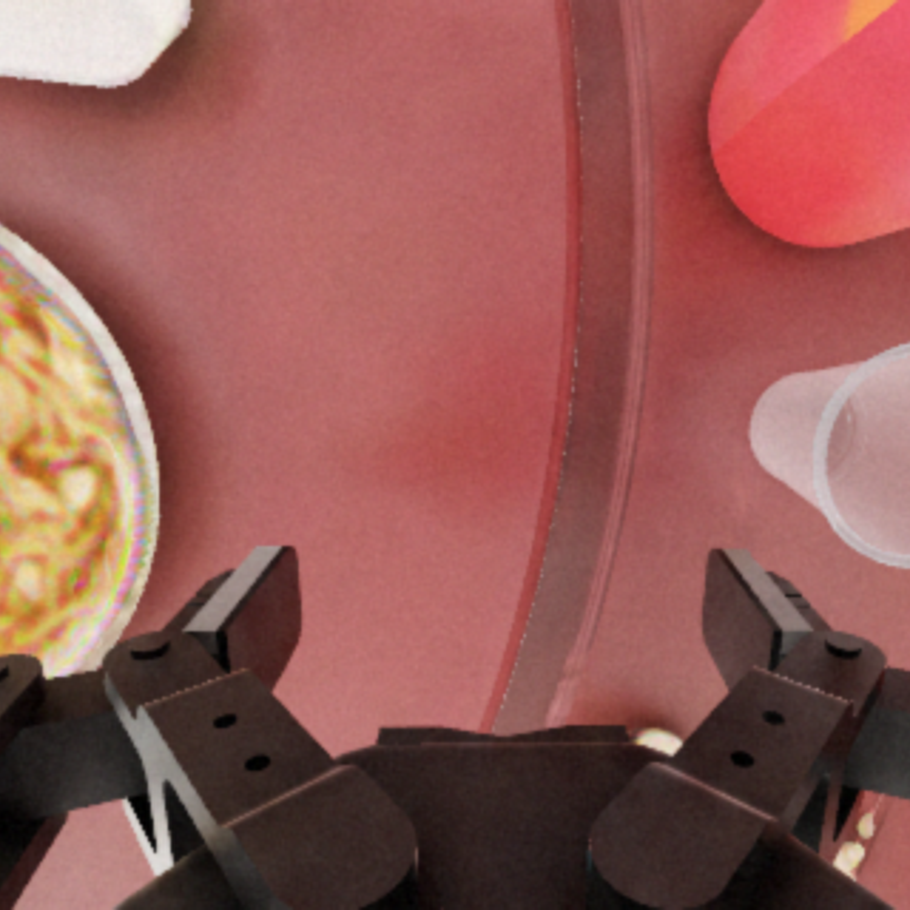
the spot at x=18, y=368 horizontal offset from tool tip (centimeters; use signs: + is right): -14
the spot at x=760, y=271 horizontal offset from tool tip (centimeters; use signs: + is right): 10
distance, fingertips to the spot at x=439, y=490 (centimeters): 10
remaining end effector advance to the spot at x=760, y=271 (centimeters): 14
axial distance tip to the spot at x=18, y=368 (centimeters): 7
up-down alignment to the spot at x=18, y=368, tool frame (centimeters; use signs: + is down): -4
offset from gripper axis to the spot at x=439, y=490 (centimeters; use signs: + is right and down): [-2, 1]
